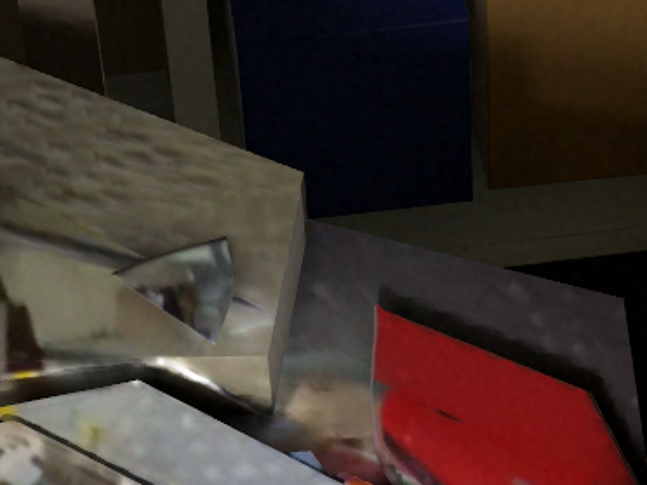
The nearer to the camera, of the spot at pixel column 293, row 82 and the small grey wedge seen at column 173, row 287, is the small grey wedge seen at column 173, row 287.
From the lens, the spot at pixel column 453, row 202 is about 190 centimeters away.
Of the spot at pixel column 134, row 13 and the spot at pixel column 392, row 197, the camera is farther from the spot at pixel column 134, row 13.
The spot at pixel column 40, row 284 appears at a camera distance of 96 centimeters.
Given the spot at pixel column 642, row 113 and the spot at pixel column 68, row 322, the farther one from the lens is the spot at pixel column 642, row 113.
